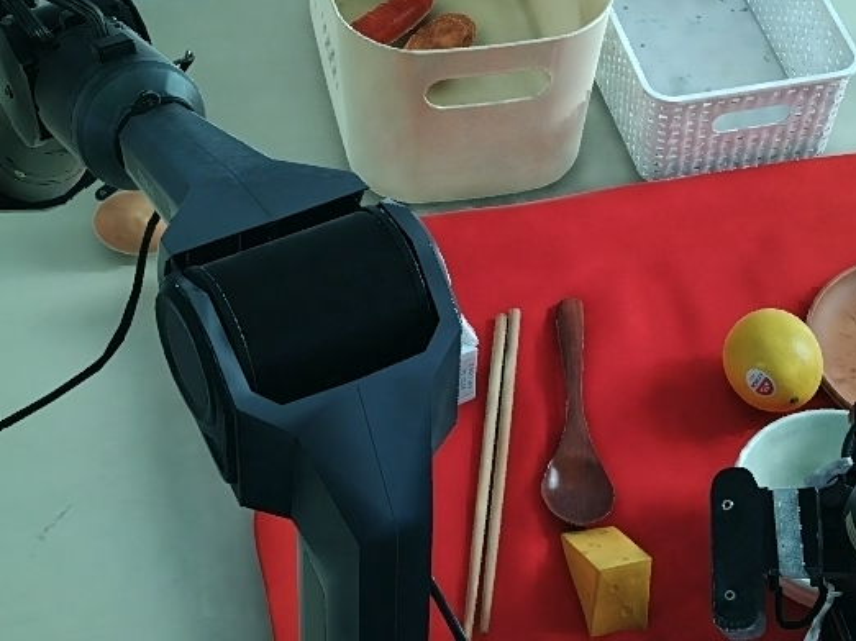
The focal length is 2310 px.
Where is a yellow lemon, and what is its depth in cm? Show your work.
Location: (778, 369)
Edges: (749, 314), (796, 408)
Size in pixels = √((796 - 749)² + (408 - 314)²) = 105 px
Real size ≈ 6.2 cm
Distance = focal length × real size / size in pixels = 2310 × 6.2 / 105 = 136.4 cm
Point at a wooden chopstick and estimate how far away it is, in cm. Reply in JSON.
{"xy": [486, 463], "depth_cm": 134.2}
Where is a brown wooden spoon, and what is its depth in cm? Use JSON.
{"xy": [568, 487], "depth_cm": 133.7}
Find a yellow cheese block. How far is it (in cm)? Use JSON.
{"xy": [625, 571], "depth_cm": 125.2}
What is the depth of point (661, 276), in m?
1.46
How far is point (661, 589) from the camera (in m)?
1.30
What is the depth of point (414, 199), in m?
1.49
